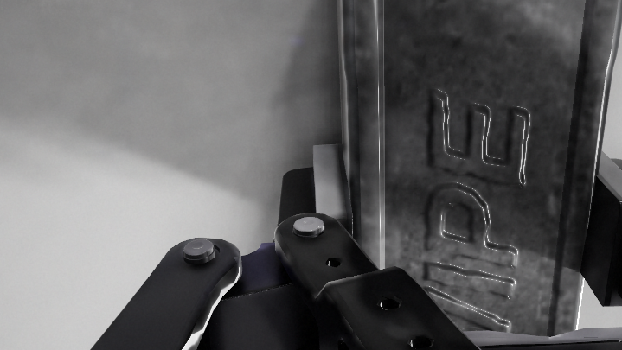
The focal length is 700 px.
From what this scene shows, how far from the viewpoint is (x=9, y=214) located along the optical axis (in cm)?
16.4

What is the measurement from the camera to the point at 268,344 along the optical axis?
11.8cm

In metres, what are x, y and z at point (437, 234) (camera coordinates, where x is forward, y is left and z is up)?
(0.141, -0.025, -0.012)

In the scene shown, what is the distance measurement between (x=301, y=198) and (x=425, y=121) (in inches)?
1.17

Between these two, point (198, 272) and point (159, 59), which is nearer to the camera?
point (198, 272)

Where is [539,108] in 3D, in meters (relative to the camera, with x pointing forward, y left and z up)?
(0.131, -0.043, 0.012)

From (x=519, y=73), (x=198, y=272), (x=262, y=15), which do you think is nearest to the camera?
(x=198, y=272)

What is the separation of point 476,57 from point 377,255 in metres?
0.044

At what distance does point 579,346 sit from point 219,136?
0.094 m

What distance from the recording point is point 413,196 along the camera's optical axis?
13.8 centimetres

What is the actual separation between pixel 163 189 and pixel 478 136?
0.075 metres

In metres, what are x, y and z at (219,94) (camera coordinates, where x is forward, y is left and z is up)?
(0.156, 0.021, 0.018)

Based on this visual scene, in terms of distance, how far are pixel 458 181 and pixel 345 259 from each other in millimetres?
39

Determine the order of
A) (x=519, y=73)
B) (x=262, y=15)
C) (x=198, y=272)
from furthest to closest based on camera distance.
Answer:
1. (x=262, y=15)
2. (x=519, y=73)
3. (x=198, y=272)

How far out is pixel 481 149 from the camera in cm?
13.4

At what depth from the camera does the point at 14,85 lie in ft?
0.496

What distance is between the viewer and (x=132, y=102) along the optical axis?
0.155 m

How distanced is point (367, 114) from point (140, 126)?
0.185ft

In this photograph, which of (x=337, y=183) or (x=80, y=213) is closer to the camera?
(x=337, y=183)

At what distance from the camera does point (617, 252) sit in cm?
12.9

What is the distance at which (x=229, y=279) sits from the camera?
0.359ft

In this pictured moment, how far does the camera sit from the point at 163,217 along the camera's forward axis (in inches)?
6.60

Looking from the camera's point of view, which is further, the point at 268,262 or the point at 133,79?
the point at 133,79
